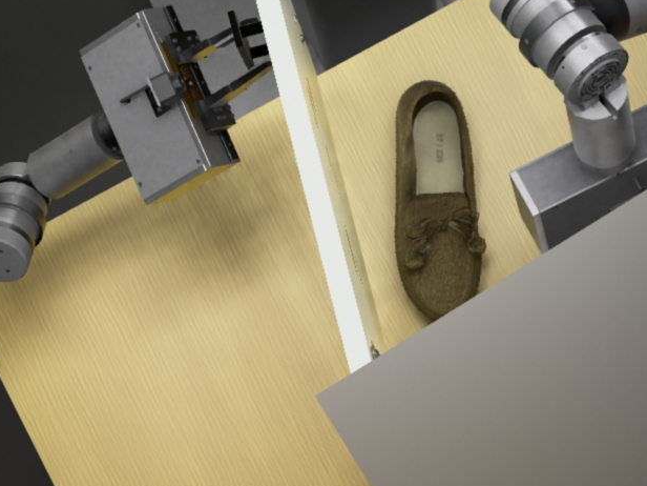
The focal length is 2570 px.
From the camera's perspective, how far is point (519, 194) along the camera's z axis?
2.03 meters

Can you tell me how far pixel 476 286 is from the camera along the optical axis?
2596 millimetres

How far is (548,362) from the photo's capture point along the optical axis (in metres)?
1.69

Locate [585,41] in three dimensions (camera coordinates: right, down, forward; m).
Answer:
(0.191, -0.147, 1.877)

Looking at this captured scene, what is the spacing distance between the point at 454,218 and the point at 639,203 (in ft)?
2.87

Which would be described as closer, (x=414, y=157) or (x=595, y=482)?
(x=595, y=482)

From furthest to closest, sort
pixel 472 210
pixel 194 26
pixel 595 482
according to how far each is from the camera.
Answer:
pixel 194 26 → pixel 472 210 → pixel 595 482

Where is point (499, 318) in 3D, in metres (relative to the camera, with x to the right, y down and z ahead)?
(0.116, 0.049, 1.695)

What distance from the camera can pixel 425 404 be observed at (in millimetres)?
1692

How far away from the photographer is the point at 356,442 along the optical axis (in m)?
1.69

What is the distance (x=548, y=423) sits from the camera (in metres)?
1.69

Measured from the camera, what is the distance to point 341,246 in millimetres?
1739

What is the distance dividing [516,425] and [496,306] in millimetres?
79

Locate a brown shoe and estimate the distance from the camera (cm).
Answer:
(433, 142), 263.0 cm

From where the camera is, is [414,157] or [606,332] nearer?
[606,332]

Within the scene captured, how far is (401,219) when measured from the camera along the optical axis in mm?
2601

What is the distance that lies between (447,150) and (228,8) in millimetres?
845

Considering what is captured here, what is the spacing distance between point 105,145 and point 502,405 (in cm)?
69.6
